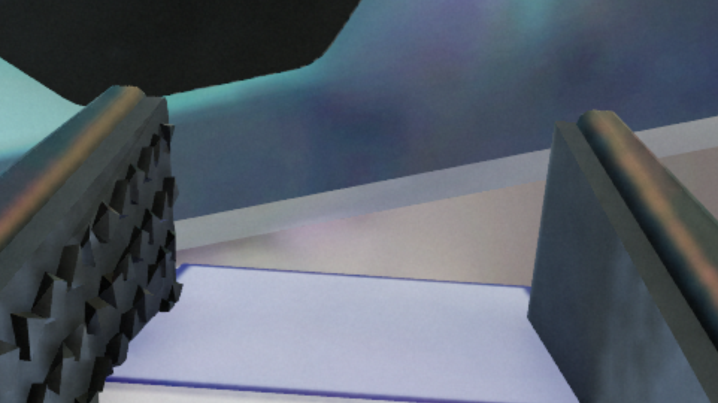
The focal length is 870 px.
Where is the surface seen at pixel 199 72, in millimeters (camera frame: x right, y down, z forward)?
(-160, -129, 871)

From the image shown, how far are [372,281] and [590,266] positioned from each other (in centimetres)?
4.2

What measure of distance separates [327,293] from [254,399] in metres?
0.03

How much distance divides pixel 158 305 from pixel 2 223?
32mm

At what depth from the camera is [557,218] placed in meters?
0.08

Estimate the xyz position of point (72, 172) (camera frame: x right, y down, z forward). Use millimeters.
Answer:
(-22, -2, 67)

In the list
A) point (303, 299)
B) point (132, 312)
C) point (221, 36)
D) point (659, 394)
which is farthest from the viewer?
point (221, 36)

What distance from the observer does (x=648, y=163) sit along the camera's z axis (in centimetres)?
7.2

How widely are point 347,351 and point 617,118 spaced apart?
3.4 centimetres

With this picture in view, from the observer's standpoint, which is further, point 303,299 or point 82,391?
point 303,299

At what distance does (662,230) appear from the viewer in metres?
0.06

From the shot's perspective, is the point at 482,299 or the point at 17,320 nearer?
the point at 17,320

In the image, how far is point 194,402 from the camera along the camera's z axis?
0.07m

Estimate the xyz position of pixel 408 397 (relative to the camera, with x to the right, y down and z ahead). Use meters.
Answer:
(0.004, 0.015, 0.068)

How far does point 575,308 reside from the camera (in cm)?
7.3

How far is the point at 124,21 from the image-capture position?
2.842ft

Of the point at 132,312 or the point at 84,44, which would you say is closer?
the point at 132,312

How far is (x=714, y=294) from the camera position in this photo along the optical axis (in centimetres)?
5.2

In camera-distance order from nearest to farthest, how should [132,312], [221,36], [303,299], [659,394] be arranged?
[659,394] < [132,312] < [303,299] < [221,36]

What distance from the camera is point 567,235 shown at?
0.08 metres

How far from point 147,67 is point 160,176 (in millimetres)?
820

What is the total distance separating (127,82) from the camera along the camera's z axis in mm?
874
